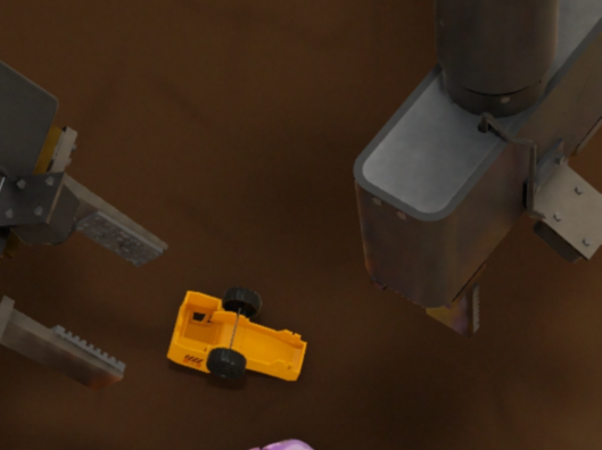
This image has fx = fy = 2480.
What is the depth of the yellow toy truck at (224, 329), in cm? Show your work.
Real size ≈ 6.9 cm
Opposite edges: (177, 317), (304, 351)
Size in pixels = √((304 − 177)² + (351 − 317)²) = 131 px
Distance from the camera = focal length × real size ÷ size in pixels = 2480 × 6.9 ÷ 131 = 130.6 cm
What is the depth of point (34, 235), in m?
1.09
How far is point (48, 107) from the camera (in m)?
1.13
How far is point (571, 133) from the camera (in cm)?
104.9
